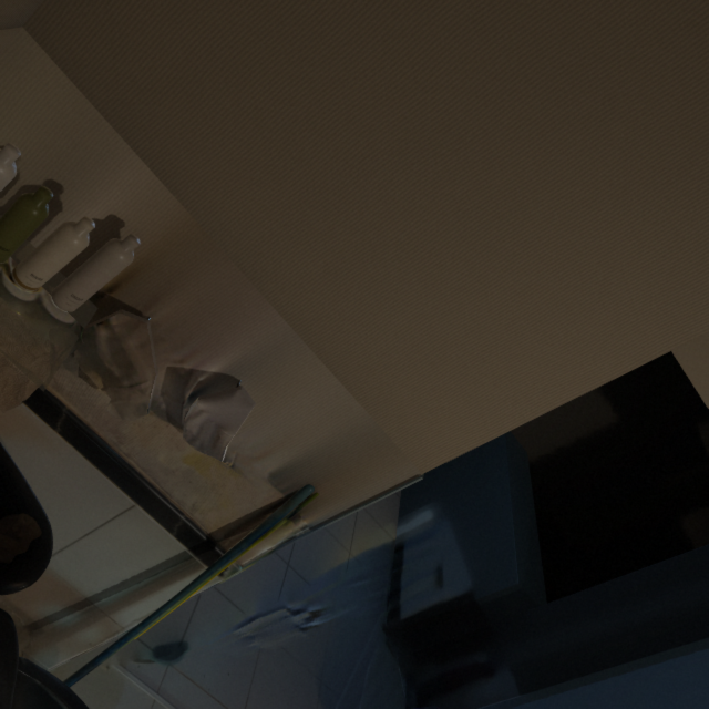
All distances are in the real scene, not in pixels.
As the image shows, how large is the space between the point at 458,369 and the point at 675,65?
0.668m

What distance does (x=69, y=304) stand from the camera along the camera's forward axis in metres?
1.349

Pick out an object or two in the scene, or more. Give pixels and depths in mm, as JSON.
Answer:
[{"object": "cream bottle", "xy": [29, 268], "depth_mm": 1273}, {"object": "tall bottle", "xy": [96, 273], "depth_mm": 1307}, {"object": "greyish cloth", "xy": [213, 421], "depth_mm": 1453}, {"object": "curved black shell", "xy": [17, 497], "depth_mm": 1488}, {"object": "patterned cloth", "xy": [26, 334], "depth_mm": 1261}, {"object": "teal pole", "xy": [237, 552], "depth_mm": 1691}]

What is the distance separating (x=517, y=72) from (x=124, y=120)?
2.305ft

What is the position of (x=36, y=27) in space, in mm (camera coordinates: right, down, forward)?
(-553, -569, 1175)

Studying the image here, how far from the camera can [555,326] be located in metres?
1.342

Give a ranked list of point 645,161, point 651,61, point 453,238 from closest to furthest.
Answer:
point 651,61 < point 645,161 < point 453,238

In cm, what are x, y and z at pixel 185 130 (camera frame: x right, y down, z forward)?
(-30.8, -41.0, 123.5)

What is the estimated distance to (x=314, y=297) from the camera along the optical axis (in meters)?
1.379

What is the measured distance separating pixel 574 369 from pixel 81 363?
1017mm

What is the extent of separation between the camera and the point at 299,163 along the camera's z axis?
1.239 metres

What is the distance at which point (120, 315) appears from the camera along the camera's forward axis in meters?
1.377

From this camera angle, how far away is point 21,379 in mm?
1225

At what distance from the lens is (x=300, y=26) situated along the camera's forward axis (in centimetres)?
112.0

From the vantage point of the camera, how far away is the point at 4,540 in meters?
1.432

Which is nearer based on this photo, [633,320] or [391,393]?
[633,320]

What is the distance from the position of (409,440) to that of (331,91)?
765mm

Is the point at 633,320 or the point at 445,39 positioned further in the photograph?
the point at 633,320
